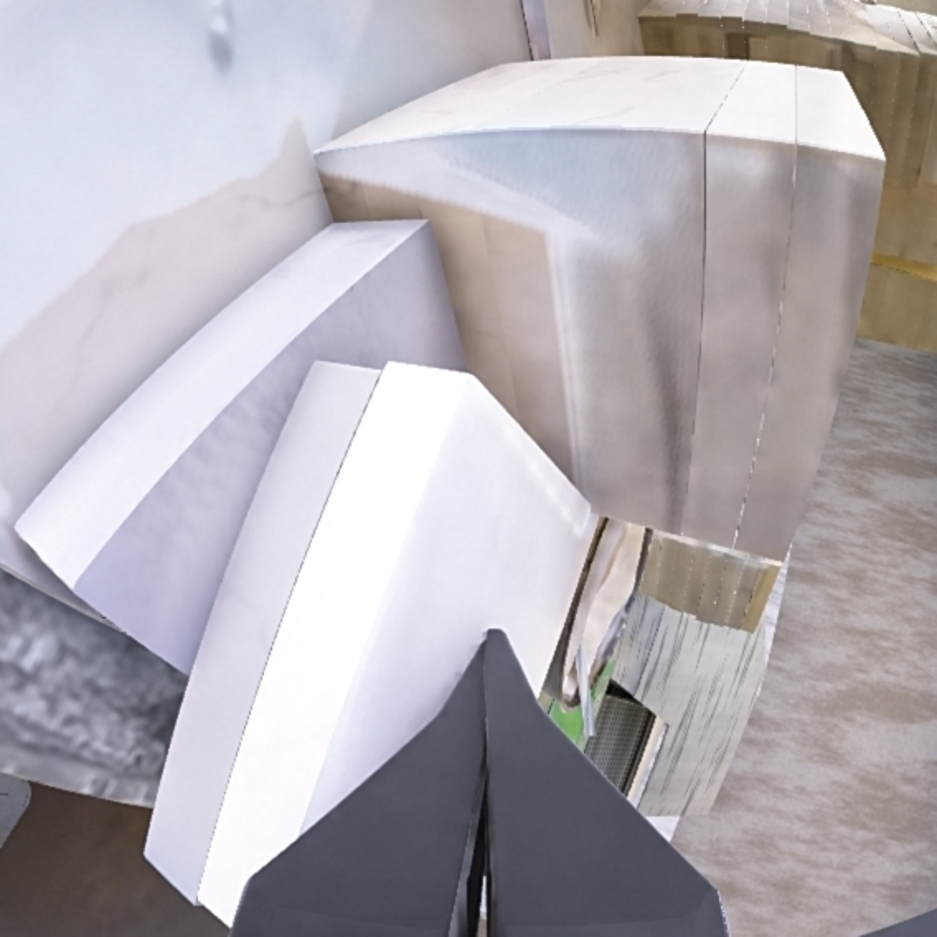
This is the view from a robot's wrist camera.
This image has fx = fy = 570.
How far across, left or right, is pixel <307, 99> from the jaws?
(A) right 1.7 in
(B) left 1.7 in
B
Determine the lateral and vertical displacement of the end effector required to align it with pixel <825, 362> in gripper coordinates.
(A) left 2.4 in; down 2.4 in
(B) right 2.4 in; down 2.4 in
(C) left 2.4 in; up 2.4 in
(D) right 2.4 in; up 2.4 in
D
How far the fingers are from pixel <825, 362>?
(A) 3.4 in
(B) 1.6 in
A
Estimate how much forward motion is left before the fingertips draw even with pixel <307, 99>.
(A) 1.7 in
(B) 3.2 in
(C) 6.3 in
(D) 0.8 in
A
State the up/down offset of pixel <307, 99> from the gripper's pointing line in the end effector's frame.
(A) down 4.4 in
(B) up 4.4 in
B
